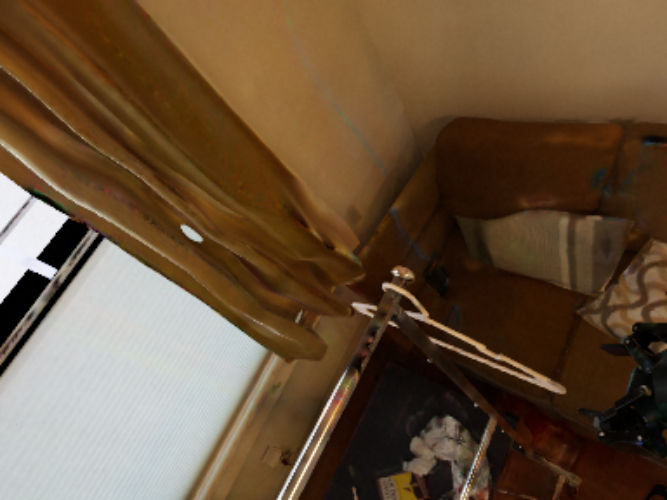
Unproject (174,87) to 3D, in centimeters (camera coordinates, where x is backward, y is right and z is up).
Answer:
(-104.9, -42.7, 43.5)

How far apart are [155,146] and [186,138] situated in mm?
111

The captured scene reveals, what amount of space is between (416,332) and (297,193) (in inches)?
37.68

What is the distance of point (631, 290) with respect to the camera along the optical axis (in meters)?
1.33

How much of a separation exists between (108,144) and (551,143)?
57.38 inches

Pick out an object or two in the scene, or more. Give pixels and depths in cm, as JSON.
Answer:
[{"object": "white plastic hanger", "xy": [560, 389], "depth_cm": 58.1}, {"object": "metal clothes rack", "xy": [322, 427], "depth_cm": 50.6}, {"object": "curtain", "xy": [136, 134], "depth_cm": 95.5}, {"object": "striped grey pillow", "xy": [567, 254], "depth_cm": 150.0}]

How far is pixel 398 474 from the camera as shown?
1523 millimetres

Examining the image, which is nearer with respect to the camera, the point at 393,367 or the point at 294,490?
the point at 294,490

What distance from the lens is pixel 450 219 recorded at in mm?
1999

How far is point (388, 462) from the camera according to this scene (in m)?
1.58

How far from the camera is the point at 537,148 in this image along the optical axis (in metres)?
1.53

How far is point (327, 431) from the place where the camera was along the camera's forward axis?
0.51m

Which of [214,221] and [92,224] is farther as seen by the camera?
[214,221]

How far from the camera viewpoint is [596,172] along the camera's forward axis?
4.692 ft

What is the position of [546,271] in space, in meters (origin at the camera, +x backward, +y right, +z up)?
(-1.593, 0.832, -0.085)

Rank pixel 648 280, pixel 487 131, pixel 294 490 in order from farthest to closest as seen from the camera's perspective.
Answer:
pixel 487 131 → pixel 648 280 → pixel 294 490

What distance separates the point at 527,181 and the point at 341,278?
2.758ft

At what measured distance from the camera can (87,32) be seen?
2.890 ft
